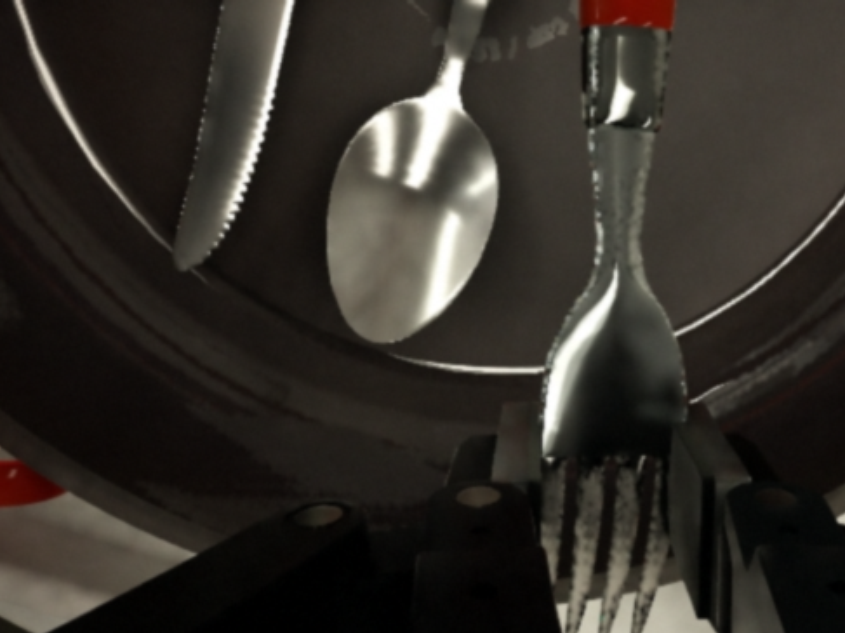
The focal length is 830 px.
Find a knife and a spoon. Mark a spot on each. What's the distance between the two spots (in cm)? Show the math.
Knife: pixel (244, 91), depth: about 20.8 cm
Spoon: pixel (379, 219), depth: about 21.6 cm
Offset in the image plane: about 4.5 cm
Depth offset = 21.6 - 20.8 = 0.8 cm
Total distance = sqrt(offset in the image plane^2 + depth offset^2) = sqrt(4.5^2 + 0.8^2) = 4.6 cm
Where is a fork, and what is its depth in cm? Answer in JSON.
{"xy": [638, 376], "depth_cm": 12.9}
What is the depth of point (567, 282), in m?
0.235
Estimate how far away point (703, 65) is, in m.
0.216
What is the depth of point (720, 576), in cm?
10.4
